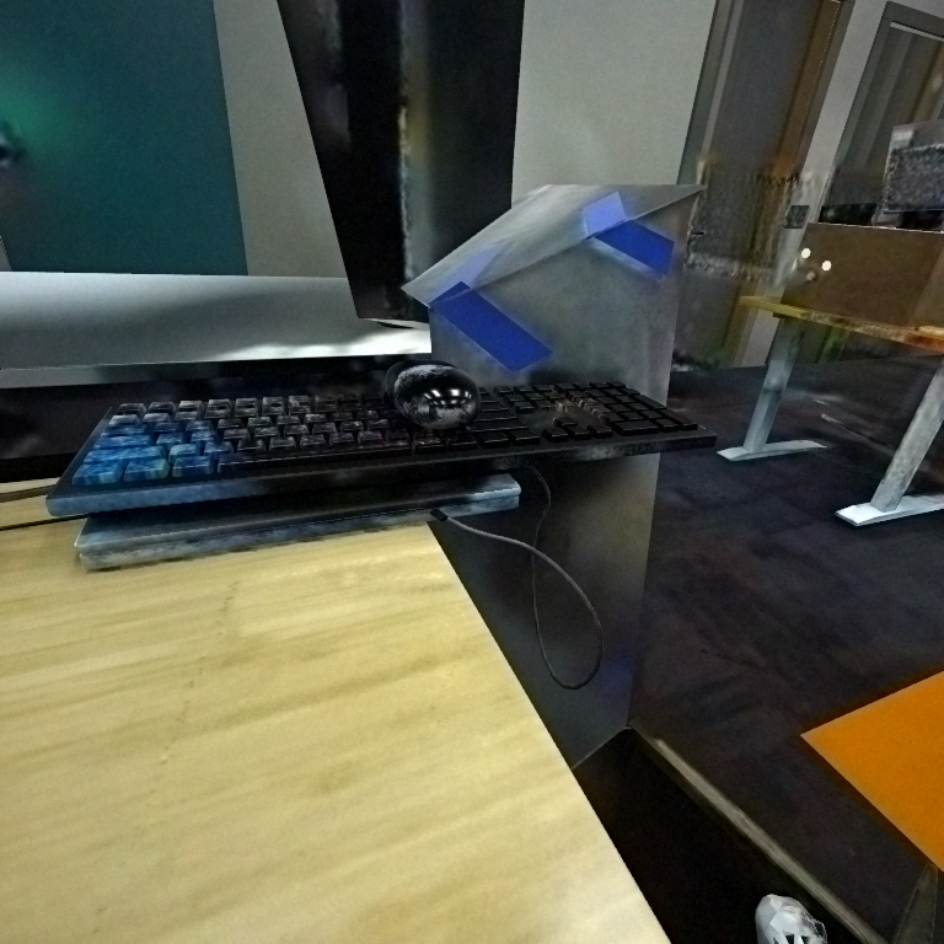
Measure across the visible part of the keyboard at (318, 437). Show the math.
True span: about 42.8 cm
Edge pixels: (69, 465), (658, 401)
Span in the image = sqrt((658 - 69)^2 + (465 - 401)^2) = 592 px
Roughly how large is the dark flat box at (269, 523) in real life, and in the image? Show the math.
True span: about 25.6 cm
Edge pixels: (74, 544), (518, 498)
Span in the image = sqrt((518 - 74)^2 + (544 - 498)^2) = 446 px
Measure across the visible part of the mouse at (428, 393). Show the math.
True span: about 6.7 cm
Edge pixels: (388, 393), (480, 393)
Span in the image = 480 - 388 = 92 px
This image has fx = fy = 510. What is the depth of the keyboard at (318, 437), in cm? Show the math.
Depth = focal length * true span / span in the image = 510 * 42.8 / 592 = 36.9 cm
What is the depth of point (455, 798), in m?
0.18
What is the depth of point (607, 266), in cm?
66.2
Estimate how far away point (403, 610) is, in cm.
26.5
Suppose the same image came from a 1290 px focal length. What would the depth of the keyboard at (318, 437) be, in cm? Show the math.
Depth = focal length * true span / span in the image = 1290 * 42.8 / 592 = 93.3 cm
